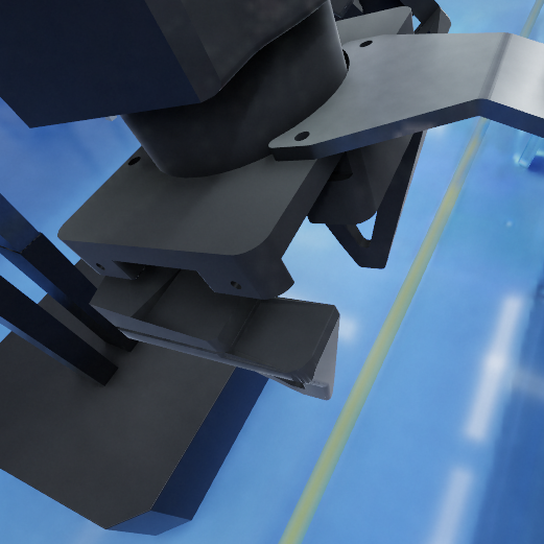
(1) Which one is more in the foreground, the spot at [234, 388] or the spot at [44, 119]?
Solution: spot at [44, 119]
(2) What's the camera depth reading for the spot at [420, 126] in centimetres?
Solution: 7.4
(3) I'm wondering how far the spot at [234, 388] is from the spot at [478, 446]. Measure in centimetres.
Solution: 63.4
(4) ok so the spot at [105, 329] and the spot at [239, 362], which one is further away from the camera in this shot
Solution: spot at [105, 329]
